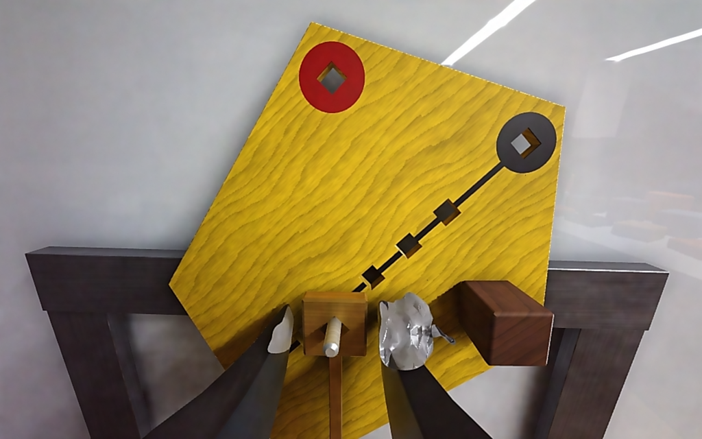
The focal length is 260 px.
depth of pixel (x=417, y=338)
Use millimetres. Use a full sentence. The estimated depth of pixel (x=417, y=338) from the camera is 82 mm.
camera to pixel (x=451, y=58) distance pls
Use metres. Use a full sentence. Seen from the camera, pixel (x=451, y=58) lies at a depth of 0.105 m.
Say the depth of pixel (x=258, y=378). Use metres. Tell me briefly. Pixel (x=258, y=378) is at a depth of 0.072 m.
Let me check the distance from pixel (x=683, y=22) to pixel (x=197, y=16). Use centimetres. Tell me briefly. As the crow flies, pixel (x=683, y=22) to pixel (x=197, y=16) is 19.1 cm.
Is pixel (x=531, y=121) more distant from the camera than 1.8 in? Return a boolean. True
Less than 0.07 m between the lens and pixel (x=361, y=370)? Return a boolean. False
